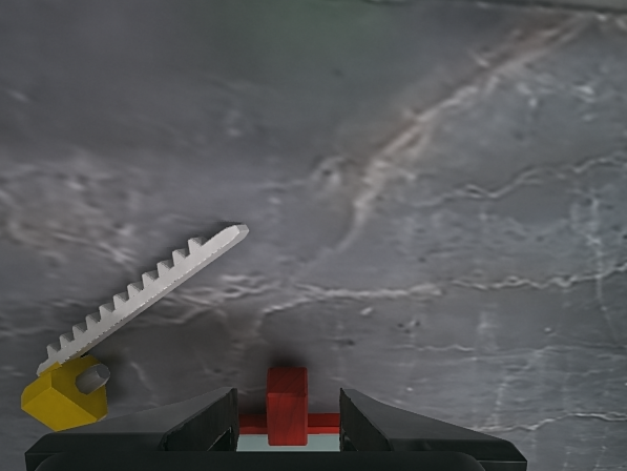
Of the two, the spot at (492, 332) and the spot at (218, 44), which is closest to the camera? the spot at (218, 44)
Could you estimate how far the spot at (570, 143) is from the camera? 14.2 centimeters
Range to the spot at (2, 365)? 17.4 centimeters
